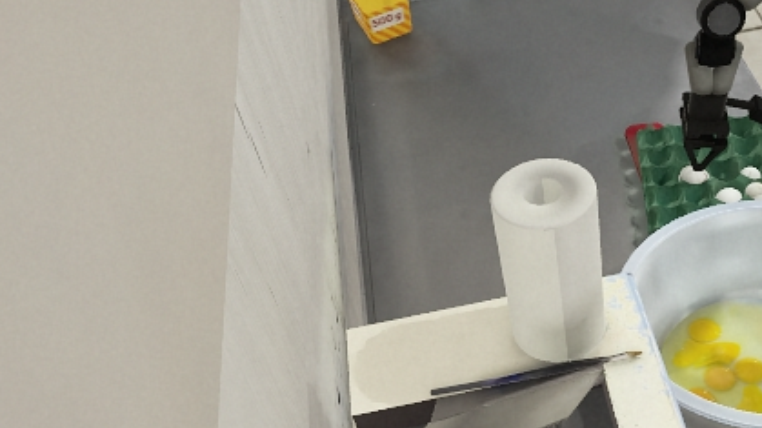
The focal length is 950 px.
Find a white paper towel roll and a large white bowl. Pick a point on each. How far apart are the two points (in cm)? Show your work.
White paper towel roll: pixel (568, 244), depth ≈ 88.2 cm
Large white bowl: pixel (739, 314), depth ≈ 145.8 cm
Offset across the image ≈ 37.5 cm
Depth offset = 145.8 - 88.2 = 57.6 cm
Straight-line distance = sqrt(offset across the image^2 + depth offset^2) = sqrt(37.5^2 + 57.6^2) = 68.7 cm
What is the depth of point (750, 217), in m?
1.412
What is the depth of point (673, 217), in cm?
159.0
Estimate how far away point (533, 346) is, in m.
1.002
